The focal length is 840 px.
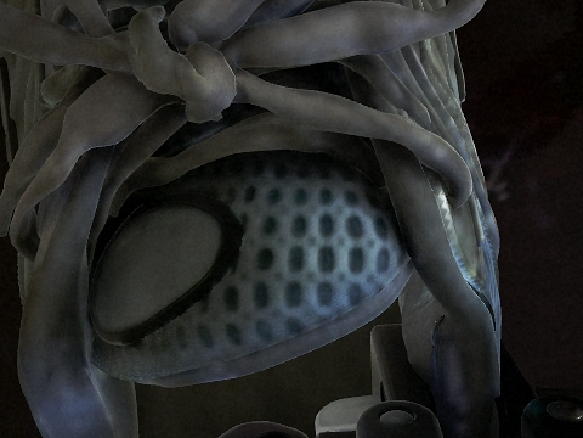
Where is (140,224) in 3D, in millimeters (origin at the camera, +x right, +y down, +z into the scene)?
(-21, 1, 119)

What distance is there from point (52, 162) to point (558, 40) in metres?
0.160

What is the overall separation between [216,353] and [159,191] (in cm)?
2.8

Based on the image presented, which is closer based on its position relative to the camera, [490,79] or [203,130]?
[203,130]

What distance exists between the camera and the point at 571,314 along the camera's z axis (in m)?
0.241

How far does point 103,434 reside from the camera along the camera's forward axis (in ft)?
0.458

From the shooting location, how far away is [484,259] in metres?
0.116

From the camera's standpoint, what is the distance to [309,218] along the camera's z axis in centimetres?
10.2

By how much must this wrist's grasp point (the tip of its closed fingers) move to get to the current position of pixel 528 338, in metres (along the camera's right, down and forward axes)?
(0.040, 0.002, 0.075)

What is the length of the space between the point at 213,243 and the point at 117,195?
2.0cm

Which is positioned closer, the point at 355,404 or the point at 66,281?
the point at 66,281

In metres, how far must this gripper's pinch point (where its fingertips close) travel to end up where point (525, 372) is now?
0.088

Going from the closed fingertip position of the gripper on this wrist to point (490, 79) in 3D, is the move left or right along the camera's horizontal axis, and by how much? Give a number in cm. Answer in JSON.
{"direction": "right", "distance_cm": 2.5}

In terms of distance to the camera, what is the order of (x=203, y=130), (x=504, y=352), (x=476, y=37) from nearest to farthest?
(x=203, y=130) → (x=504, y=352) → (x=476, y=37)

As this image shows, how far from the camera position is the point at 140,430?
0.187 m

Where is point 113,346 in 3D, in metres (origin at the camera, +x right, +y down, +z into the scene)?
(-0.025, 0.018, 0.119)

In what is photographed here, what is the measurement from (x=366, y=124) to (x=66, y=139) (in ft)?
0.120

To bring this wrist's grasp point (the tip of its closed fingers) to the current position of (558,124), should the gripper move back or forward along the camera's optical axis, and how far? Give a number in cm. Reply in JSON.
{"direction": "forward", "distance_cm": 5.9}

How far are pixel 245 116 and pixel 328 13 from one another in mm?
22

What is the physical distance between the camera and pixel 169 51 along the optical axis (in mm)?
95

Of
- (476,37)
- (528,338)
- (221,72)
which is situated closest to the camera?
(221,72)

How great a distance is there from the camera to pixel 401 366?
145 millimetres

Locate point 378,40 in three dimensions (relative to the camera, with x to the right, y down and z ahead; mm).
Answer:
(10, -21, 99)

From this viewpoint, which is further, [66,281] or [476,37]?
[476,37]

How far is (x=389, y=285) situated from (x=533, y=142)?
13.9cm

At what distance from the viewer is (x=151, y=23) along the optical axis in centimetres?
9.4

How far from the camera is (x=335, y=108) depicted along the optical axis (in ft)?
0.321
